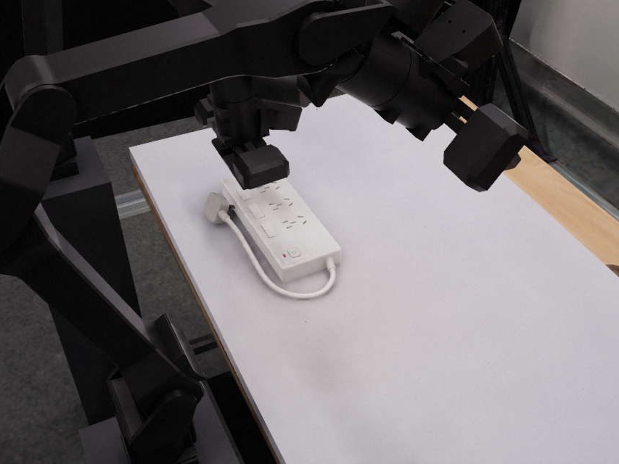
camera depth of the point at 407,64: 58.6 centimeters
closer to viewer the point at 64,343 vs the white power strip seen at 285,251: The white power strip seen at 285,251
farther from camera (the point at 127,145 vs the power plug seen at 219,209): The point at 127,145
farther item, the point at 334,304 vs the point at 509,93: The point at 509,93
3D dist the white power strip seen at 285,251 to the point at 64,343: 52.8 centimeters
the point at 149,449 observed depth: 69.6 centimeters
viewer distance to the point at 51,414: 156.5 centimeters
